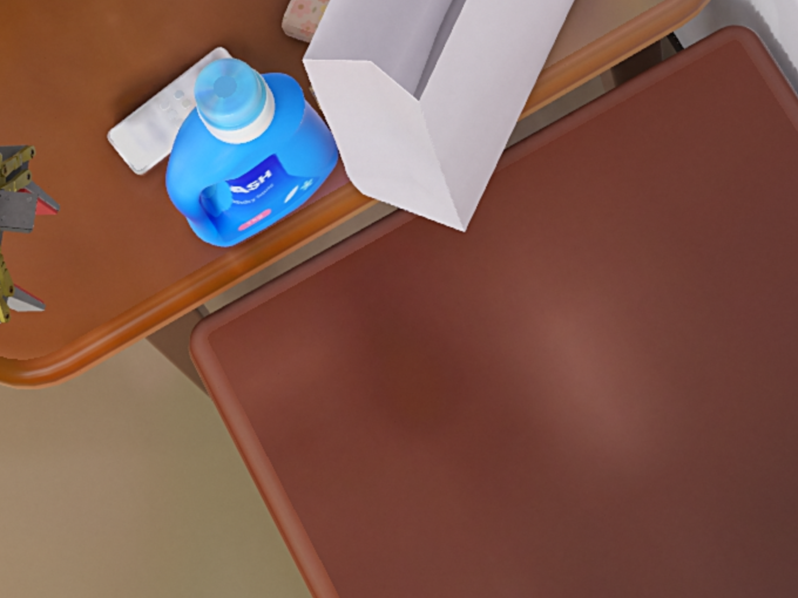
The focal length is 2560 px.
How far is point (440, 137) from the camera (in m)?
2.126
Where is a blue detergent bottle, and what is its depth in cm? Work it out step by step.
Position in the image: (201, 179)
Opposite edges: (173, 204), (315, 110)
Span in pixels = √((315 - 173)² + (204 - 110)²) = 170 px
Actual span ≈ 14.7 cm
Depth = focal length × actual span / span in pixels = 2560 × 14.7 / 170 = 221.4 cm
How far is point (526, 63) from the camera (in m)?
2.325
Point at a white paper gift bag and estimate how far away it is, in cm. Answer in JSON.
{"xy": [453, 54], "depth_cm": 206.8}
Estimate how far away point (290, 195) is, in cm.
231.9
